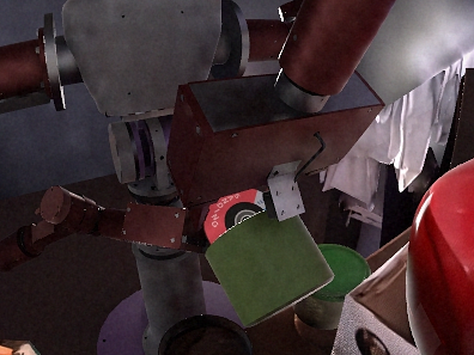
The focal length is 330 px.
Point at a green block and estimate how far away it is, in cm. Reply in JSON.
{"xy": [274, 259], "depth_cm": 26.8}
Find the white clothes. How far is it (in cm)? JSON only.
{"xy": [380, 144], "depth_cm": 84.2}
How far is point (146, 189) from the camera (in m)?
0.633
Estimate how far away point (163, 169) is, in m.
0.614
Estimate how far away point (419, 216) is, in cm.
25.4
